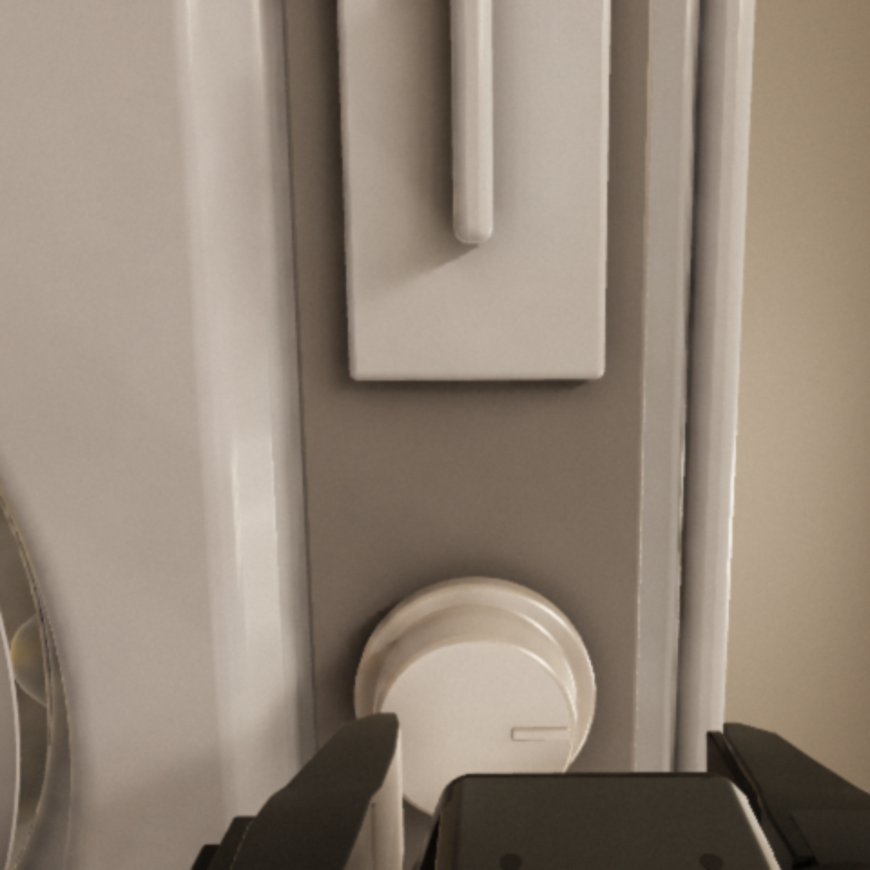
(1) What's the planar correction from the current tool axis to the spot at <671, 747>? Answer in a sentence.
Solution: In the tool frame, pointing the fingers straight at the spot at <671, 747> calls for a shift of 3.0 cm to the right and 2.0 cm down.
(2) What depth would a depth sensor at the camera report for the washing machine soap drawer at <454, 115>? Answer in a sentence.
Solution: The distance from the camera to the washing machine soap drawer is 14.1 cm.
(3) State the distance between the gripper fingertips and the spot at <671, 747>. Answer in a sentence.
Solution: The spot at <671, 747> sits 5.0 cm from the gripper's fingertips.
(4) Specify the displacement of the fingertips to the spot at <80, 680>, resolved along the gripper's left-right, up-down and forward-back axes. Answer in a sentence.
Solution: Your fingertips get to the spot at <80, 680> if you move the hand 8.8 cm to the left, 0.7 cm up and 1.4 cm forward.
